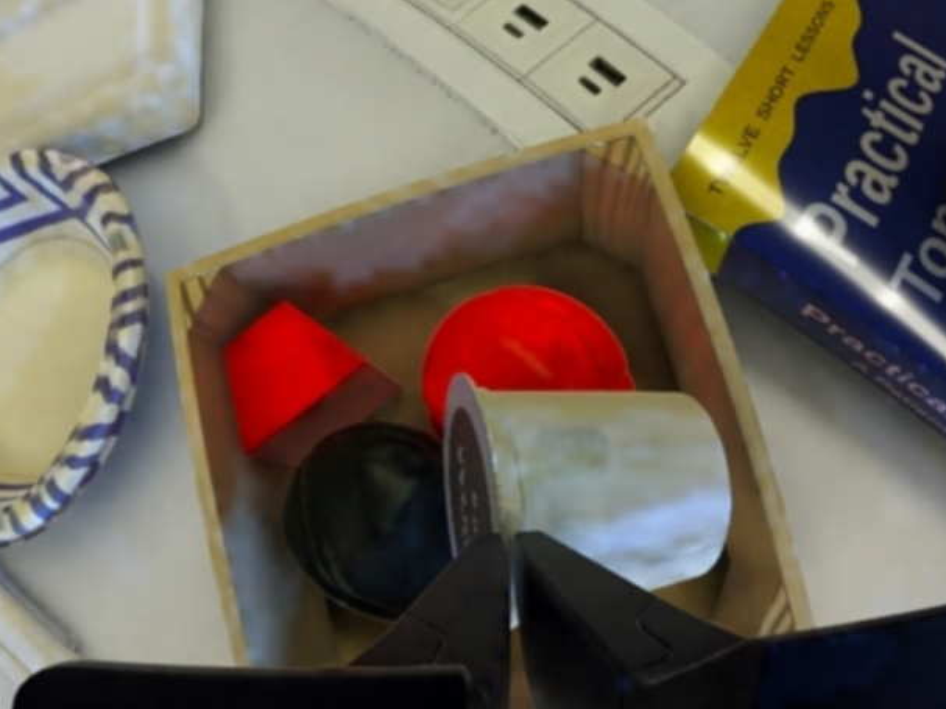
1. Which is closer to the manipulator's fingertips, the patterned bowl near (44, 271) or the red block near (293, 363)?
the red block
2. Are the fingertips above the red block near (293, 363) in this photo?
no
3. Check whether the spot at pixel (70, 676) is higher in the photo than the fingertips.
no
